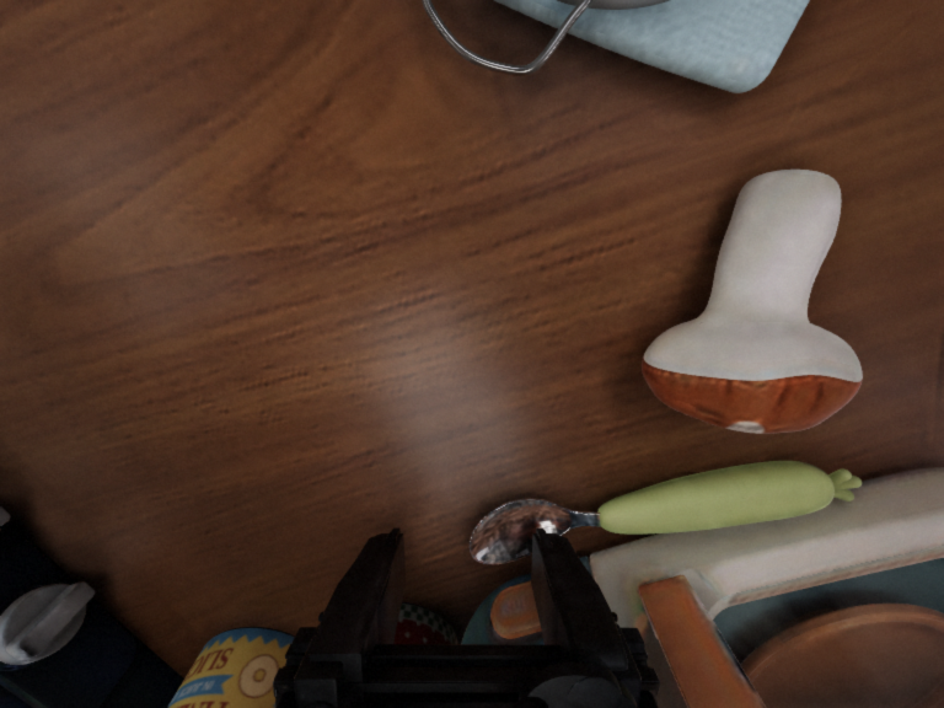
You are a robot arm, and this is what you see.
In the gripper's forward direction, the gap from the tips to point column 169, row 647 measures 4 centimeters.
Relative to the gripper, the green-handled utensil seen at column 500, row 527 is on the right.
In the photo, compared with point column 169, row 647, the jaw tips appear higher.
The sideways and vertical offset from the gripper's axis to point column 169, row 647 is 16 centimeters to the left and 9 centimeters down.
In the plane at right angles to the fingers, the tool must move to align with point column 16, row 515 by 20 centimeters to the left and 0 centimeters up.
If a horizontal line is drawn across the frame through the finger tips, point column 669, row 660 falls below it.
